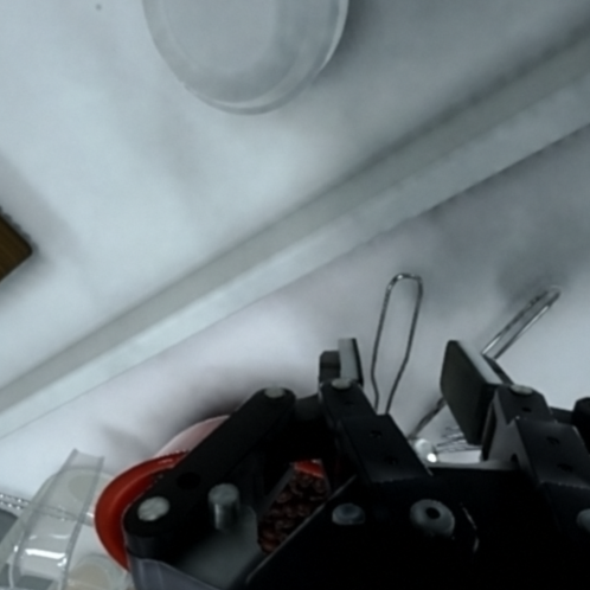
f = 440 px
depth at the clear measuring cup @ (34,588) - 19 cm.
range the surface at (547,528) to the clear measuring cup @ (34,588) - 24 cm.
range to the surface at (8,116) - 16 cm.
